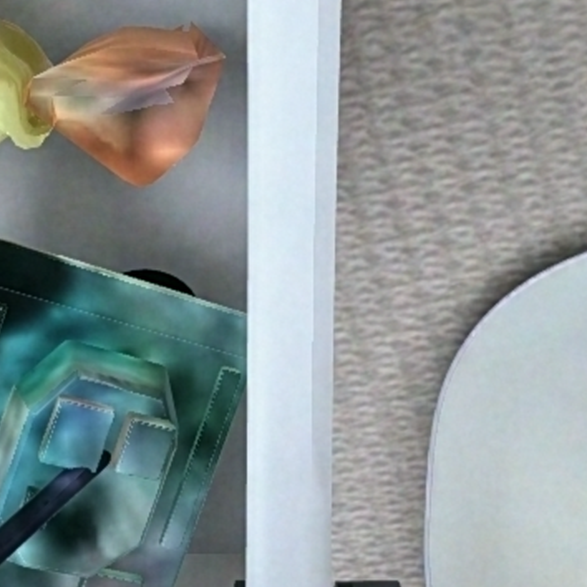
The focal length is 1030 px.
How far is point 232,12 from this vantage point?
0.13m

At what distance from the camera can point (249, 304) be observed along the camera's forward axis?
3.80 inches

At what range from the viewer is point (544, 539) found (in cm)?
37.1

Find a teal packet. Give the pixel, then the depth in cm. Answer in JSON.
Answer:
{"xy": [45, 556], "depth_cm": 10.7}

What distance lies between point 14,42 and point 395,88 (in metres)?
0.22

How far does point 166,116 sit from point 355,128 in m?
0.23

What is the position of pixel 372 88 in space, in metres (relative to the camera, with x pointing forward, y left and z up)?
(0.318, -0.024, 0.063)

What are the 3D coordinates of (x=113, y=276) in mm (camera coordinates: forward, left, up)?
(113, 20, 2)

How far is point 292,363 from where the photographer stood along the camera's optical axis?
9.7 centimetres

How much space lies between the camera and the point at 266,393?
0.10 meters

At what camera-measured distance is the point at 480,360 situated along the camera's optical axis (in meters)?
0.34

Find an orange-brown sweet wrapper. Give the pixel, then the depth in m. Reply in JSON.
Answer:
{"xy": [158, 97], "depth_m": 0.099}

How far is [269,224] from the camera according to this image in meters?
0.09

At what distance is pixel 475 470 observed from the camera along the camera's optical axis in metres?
0.35

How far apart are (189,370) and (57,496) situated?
0.02 m

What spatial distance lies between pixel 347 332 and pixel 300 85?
0.850 ft
